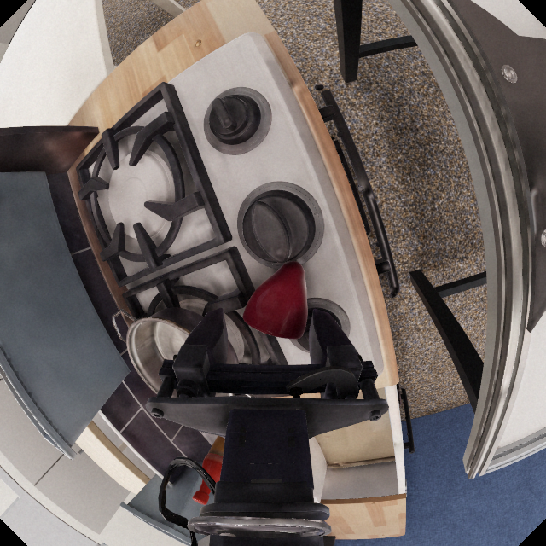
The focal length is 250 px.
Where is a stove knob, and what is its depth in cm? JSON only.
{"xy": [276, 225], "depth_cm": 14.3}
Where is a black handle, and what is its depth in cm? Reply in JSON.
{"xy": [409, 428], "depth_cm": 44.7}
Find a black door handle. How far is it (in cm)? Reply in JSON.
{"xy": [378, 225], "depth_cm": 20.6}
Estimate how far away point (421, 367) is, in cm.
75.0
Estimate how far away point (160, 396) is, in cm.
9.2
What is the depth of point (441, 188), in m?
0.556
